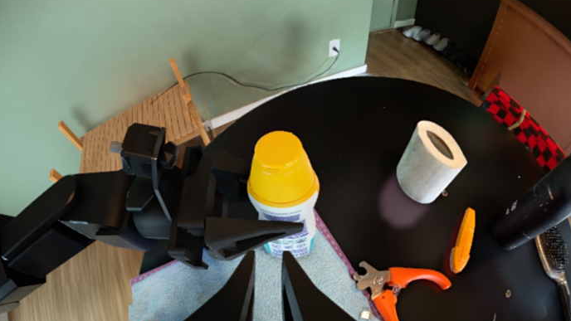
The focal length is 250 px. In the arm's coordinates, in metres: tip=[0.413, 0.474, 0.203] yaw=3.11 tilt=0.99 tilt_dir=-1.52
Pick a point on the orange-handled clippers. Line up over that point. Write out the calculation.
Orange-handled clippers: pixel (384, 306)
Spot straight below the gripper: (285, 294)
Gap right in the picture ≈ 0.125 m
Gap up in the picture ≈ -0.027 m
Picture right, in the arm's axes = (cos(yaw), sin(yaw)) = (cos(3.11), sin(3.11)) = (-1.000, 0.032)
Picture up, in the arm's axes = (-sin(yaw), cos(yaw)) = (-0.032, -1.000)
Move = gap right * picture right + gap up * picture up = 0.125 * (-1.000, 0.032) + (-0.027) * (-0.032, -1.000) = (-0.124, 0.031) m
Target = tip + move = (0.413, 0.474) + (-0.124, 0.031) = (0.289, 0.505) m
Length of the move = sqrt((-0.124)^2 + 0.031^2) = 0.128 m
Lined up already (within 0.02 m)? 0.128 >= 0.02, so no
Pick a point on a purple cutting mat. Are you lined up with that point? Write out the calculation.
Purple cutting mat: pixel (334, 244)
Spot straight below the gripper: (285, 294)
Gap right in the picture ≈ 0.067 m
Gap up in the picture ≈ 0.065 m
Picture right, in the arm's axes = (cos(yaw), sin(yaw)) = (cos(3.11), sin(3.11)) = (-1.000, 0.032)
Picture up, in the arm's axes = (-sin(yaw), cos(yaw)) = (-0.032, -1.000)
Move = gap right * picture right + gap up * picture up = 0.067 * (-1.000, 0.032) + 0.065 * (-0.032, -1.000) = (-0.069, -0.063) m
Target = tip + move = (0.413, 0.474) + (-0.069, -0.063) = (0.344, 0.411) m
Length of the move = sqrt((-0.069)^2 + (-0.063)^2) = 0.093 m
Lined up (within 0.02 m)? 0.093 >= 0.02, so no
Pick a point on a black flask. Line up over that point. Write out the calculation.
Black flask: pixel (509, 221)
Spot straight below the gripper: (285, 294)
Gap right in the picture ≈ 0.353 m
Gap up in the picture ≈ 0.048 m
Picture right, in the arm's axes = (cos(yaw), sin(yaw)) = (cos(3.11), sin(3.11)) = (-1.000, 0.032)
Picture up, in the arm's axes = (-sin(yaw), cos(yaw)) = (-0.032, -1.000)
Move = gap right * picture right + gap up * picture up = 0.353 * (-1.000, 0.032) + 0.048 * (-0.032, -1.000) = (-0.355, -0.037) m
Target = tip + move = (0.413, 0.474) + (-0.355, -0.037) = (0.058, 0.437) m
Length of the move = sqrt((-0.355)^2 + (-0.037)^2) = 0.357 m
Lined up already (within 0.02 m)? 0.357 >= 0.02, so no
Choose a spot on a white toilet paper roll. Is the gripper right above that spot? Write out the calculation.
White toilet paper roll: pixel (427, 153)
Spot straight below the gripper: (285, 294)
Gap right in the picture ≈ 0.189 m
Gap up in the picture ≈ 0.140 m
Picture right, in the arm's axes = (cos(yaw), sin(yaw)) = (cos(3.11), sin(3.11)) = (-1.000, 0.032)
Picture up, in the arm's axes = (-sin(yaw), cos(yaw)) = (-0.032, -1.000)
Move = gap right * picture right + gap up * picture up = 0.189 * (-1.000, 0.032) + 0.140 * (-0.032, -1.000) = (-0.193, -0.134) m
Target = tip + move = (0.413, 0.474) + (-0.193, -0.134) = (0.220, 0.340) m
Length of the move = sqrt((-0.193)^2 + (-0.134)^2) = 0.235 m
Lined up (within 0.02 m)? 0.235 >= 0.02, so no
